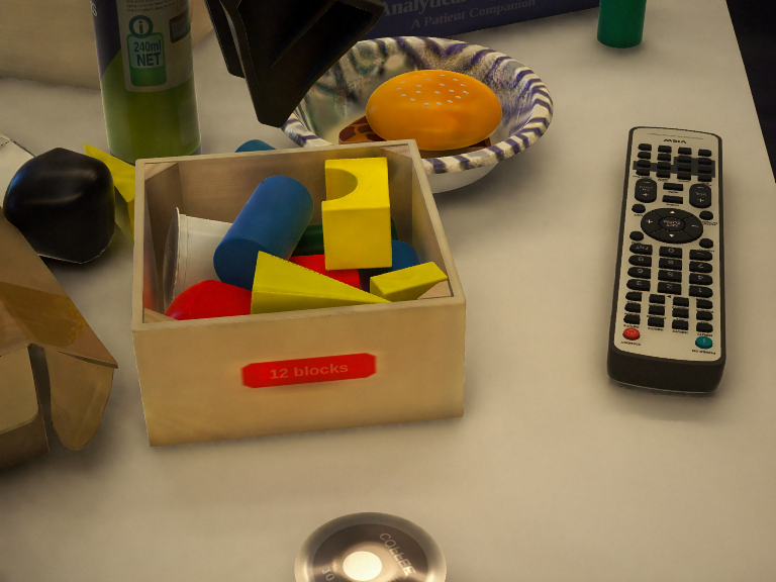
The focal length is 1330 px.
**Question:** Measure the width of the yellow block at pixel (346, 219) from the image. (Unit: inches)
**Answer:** Around 1.1 inches, I'd say.

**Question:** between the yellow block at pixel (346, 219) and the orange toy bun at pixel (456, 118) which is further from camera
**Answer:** It would be the orange toy bun.

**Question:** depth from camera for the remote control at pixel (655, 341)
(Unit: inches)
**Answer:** Maybe 22.6 inches.

